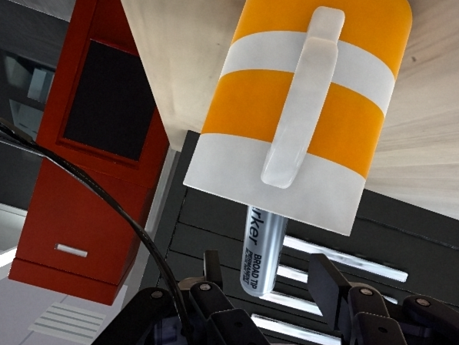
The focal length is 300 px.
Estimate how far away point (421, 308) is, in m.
0.110
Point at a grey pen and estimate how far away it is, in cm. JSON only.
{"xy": [263, 230], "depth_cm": 14.8}
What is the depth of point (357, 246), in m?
0.568
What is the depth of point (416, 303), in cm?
11.3
